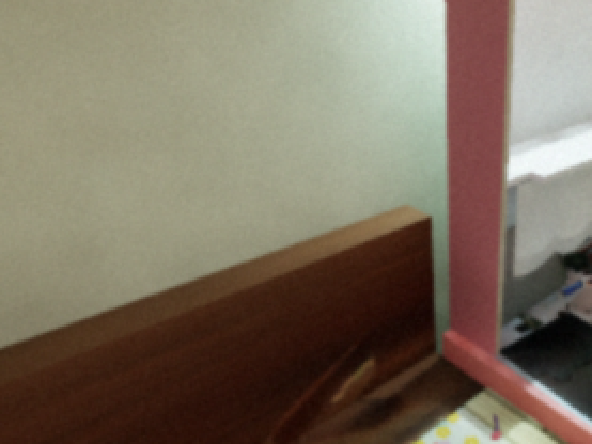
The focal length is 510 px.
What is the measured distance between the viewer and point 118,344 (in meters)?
0.93

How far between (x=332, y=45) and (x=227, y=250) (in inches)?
16.95

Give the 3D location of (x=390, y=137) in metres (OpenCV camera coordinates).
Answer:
(0.219, -0.190, 1.151)

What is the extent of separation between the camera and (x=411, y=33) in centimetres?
109.0

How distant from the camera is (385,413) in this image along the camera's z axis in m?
1.18

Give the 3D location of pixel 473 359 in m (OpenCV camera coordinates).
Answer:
(0.430, 0.338, 1.178)

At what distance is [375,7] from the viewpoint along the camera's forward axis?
1036 mm

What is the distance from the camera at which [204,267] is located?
105.8 cm

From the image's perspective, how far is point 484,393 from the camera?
1.14 meters

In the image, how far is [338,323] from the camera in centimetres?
112.8

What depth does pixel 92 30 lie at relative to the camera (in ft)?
2.87

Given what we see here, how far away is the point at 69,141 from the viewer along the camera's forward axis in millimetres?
907

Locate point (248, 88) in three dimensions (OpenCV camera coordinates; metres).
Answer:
(-0.052, -0.229, 0.986)
